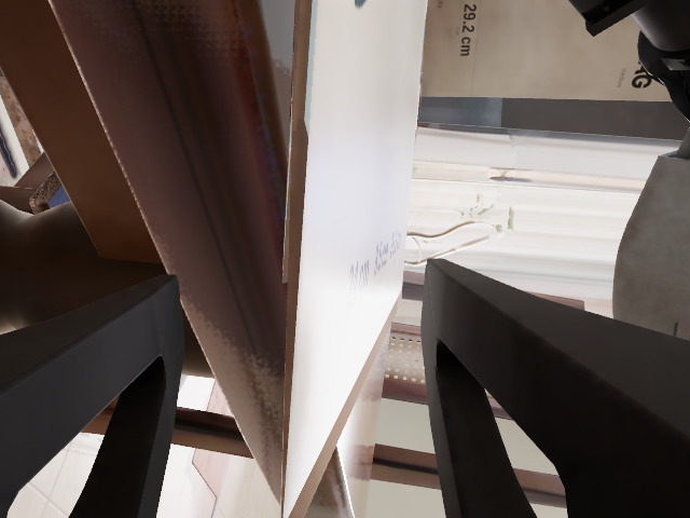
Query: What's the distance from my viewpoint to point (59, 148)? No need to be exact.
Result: 28 centimetres
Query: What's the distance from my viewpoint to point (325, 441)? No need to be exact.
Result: 14 centimetres
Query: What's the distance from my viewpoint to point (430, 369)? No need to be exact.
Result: 11 centimetres
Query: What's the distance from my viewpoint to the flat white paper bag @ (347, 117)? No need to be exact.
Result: 13 centimetres
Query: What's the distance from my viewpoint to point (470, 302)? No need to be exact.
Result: 8 centimetres
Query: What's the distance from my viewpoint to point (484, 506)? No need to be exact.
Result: 9 centimetres
